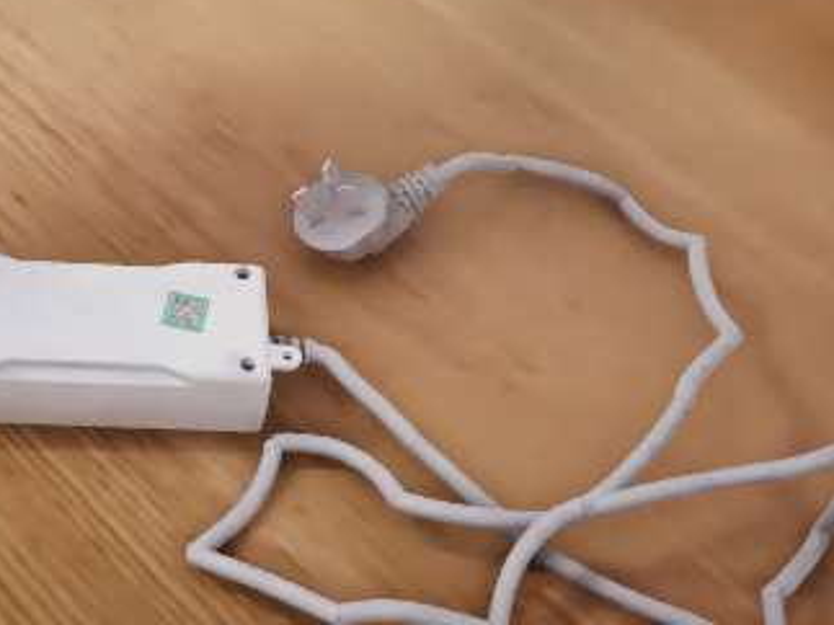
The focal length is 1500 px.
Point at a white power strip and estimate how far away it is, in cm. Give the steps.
Location: (197, 321)
Endpoints: (79, 426), (87, 263)
Size in the image = √((87 - 79)² + (426 - 263)²) = 163 px
Actual size ≈ 5.6 cm
Depth = focal length × actual size / size in the image = 1500 × 5.6 / 163 = 51.5 cm
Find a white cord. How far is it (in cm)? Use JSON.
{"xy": [349, 225], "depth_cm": 55.9}
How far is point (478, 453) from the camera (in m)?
0.524
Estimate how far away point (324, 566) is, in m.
0.487
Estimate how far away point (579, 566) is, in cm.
48.9
